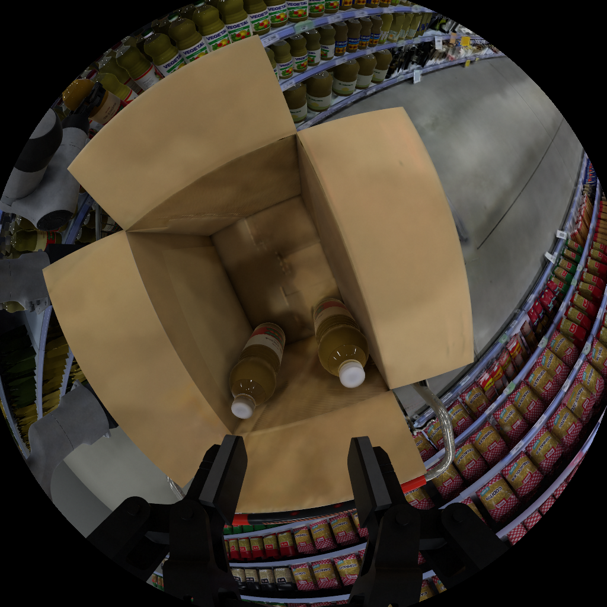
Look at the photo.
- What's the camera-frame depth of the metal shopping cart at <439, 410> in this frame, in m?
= 0.291
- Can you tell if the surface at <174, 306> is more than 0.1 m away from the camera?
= Yes.
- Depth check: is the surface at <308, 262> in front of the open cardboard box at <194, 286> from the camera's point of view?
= No.
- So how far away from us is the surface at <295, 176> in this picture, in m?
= 0.319
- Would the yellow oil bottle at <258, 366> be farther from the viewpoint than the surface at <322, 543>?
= No.
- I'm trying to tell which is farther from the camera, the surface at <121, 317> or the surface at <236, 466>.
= surface at <121, 317>
